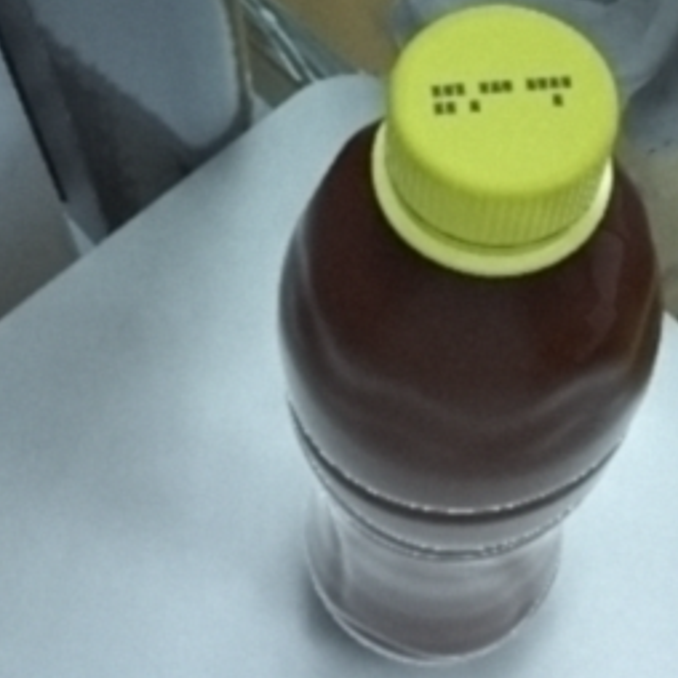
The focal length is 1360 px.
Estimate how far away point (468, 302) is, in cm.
18.7
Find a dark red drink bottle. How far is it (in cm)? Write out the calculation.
Pixel: (412, 500)
Edge pixels: (280, 372), (632, 426)
Apparent size = √((632 − 280)² + (426 − 372)²) = 356 px
True size ≈ 5.7 cm
Distance from the camera = focal length × true size / apparent size = 1360 × 5.7 / 356 = 21.8 cm
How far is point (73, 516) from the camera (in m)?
0.364
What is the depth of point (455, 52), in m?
0.174
